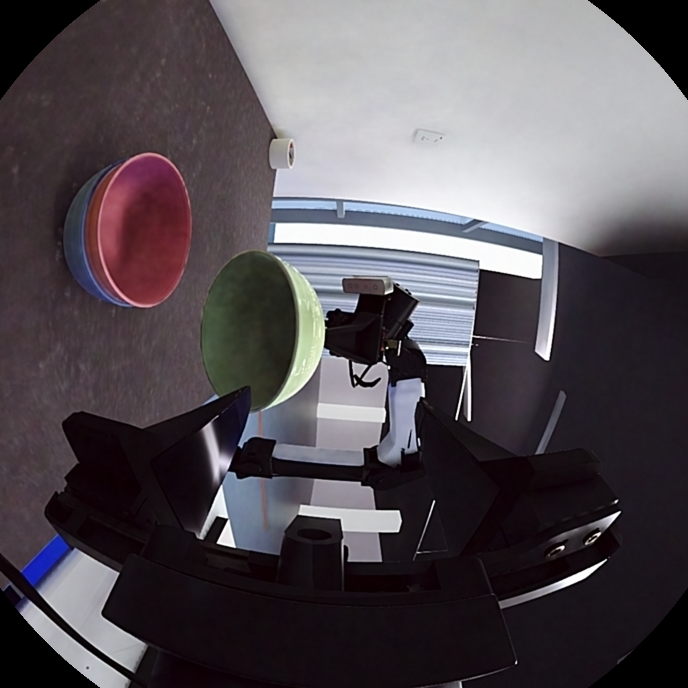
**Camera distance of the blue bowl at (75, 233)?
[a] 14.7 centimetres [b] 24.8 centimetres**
a

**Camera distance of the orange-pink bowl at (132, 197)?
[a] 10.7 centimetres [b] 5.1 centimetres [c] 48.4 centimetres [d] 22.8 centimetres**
d

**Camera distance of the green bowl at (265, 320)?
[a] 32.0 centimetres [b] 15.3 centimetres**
a

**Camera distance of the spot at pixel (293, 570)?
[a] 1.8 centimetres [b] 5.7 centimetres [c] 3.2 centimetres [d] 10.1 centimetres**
c

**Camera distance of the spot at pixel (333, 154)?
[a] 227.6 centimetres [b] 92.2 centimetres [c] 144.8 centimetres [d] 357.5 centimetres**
b

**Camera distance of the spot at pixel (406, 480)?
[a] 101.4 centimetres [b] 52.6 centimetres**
b

